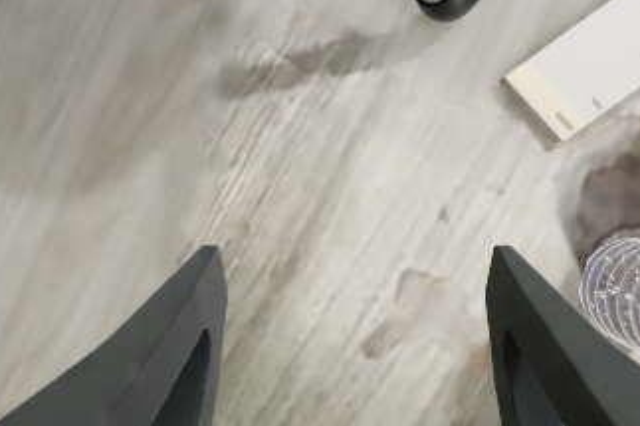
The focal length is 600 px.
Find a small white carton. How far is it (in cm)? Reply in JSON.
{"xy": [629, 30], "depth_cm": 35.5}
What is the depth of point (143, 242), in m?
0.368
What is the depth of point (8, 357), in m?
0.367
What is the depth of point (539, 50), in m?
0.371
